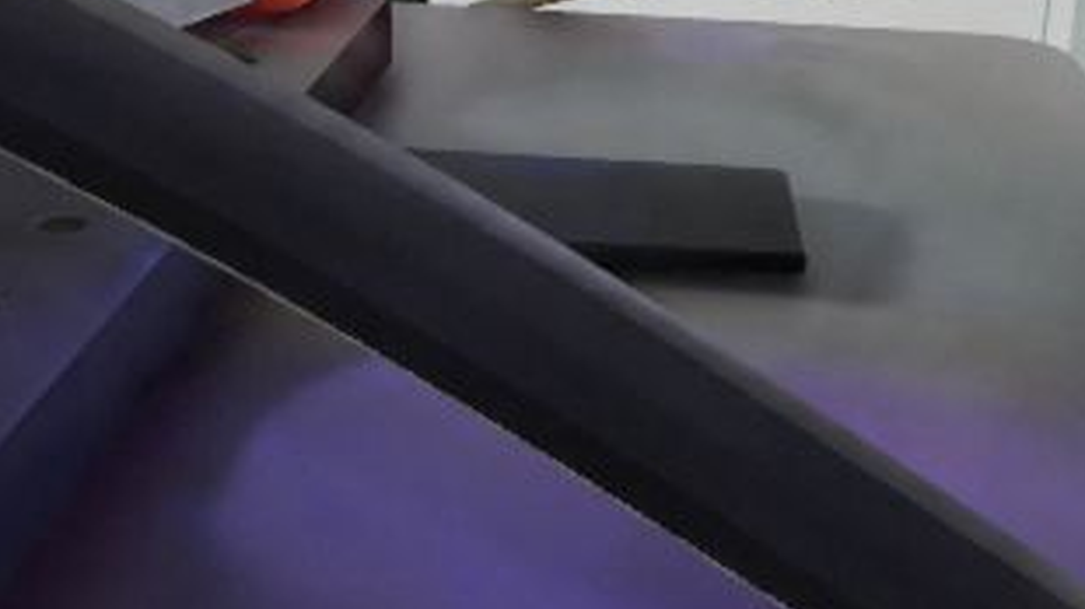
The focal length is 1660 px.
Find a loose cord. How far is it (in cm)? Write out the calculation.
Location: (589, 404)
Edge pixels: (639, 517), (735, 353)
Apparent size = √((735 − 639)² + (517 − 353)²) = 190 px
True size ≈ 1.1 cm
Depth = focal length × true size / apparent size = 1660 × 1.1 / 190 = 9.6 cm
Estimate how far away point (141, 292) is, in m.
0.18
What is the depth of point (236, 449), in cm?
17.1
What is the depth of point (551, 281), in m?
0.09
